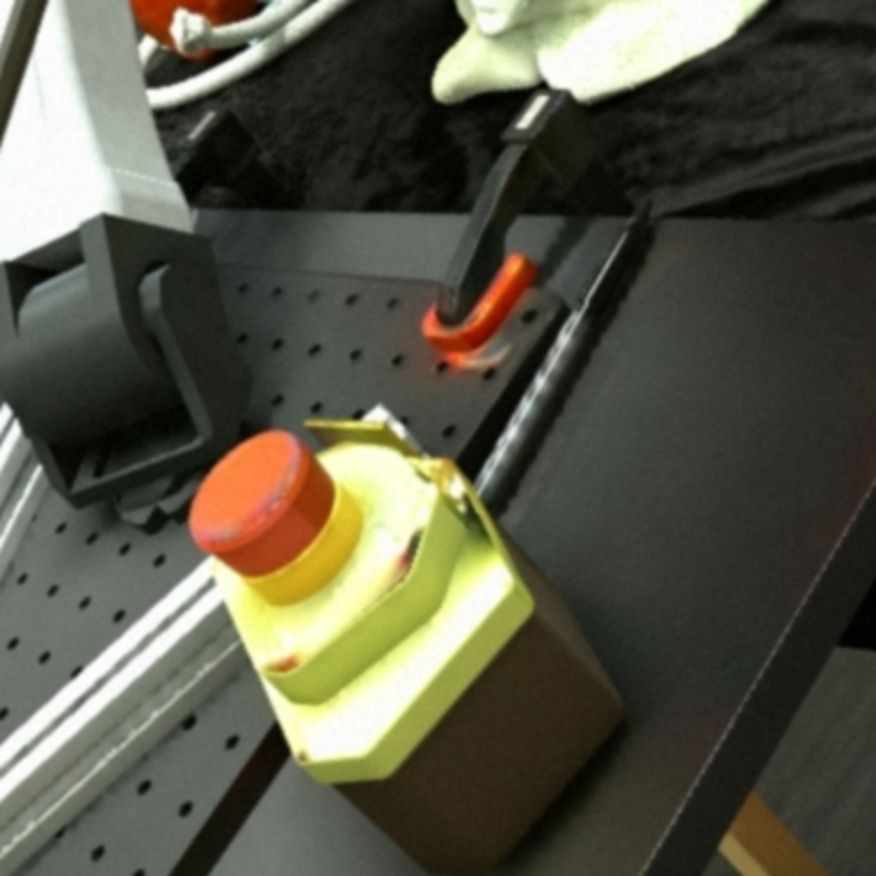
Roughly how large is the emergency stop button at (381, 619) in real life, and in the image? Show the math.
Physical span ≈ 12.9 cm
Endpoints: (240, 445), (541, 816)
Span in the image = √((541 - 240)² + (816 - 445)²) = 478 px
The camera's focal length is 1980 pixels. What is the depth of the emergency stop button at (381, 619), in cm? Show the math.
Depth = focal length · physical span / span in the image = 1980 · 12.9 / 478 = 53.4 cm
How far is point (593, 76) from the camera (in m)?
0.895
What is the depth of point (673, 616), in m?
0.558
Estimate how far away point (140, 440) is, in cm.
76.0
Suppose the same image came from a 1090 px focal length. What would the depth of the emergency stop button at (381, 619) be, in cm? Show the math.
Depth = focal length · physical span / span in the image = 1090 · 12.9 / 478 = 29.4 cm
